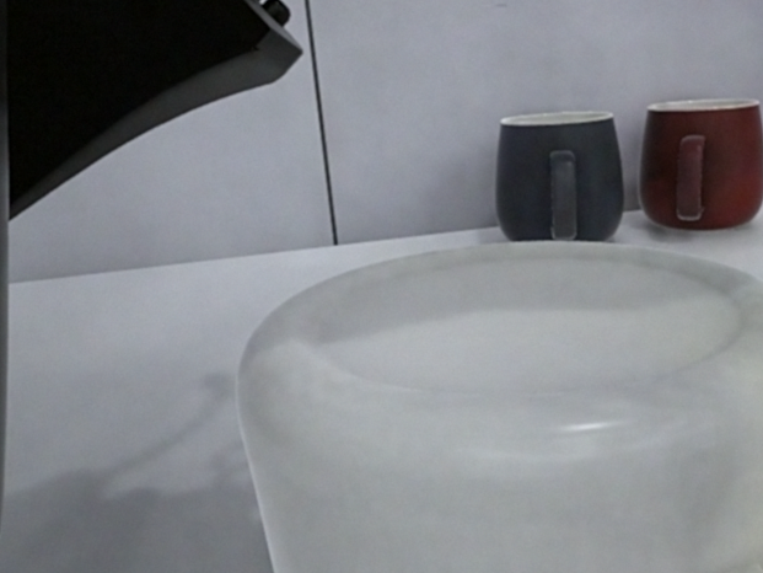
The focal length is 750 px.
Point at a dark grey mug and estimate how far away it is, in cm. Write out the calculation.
Position in the image: (578, 189)
Edge pixels: (495, 177), (622, 177)
Size in the image = 622 - 495 = 127 px
Physical size ≈ 8.7 cm
Distance = focal length * physical size / size in the image = 750 * 8.7 / 127 = 51.4 cm
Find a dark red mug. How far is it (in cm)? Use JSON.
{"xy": [718, 175], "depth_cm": 51.9}
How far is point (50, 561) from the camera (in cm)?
21.6
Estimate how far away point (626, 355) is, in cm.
10.3
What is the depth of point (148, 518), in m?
0.234
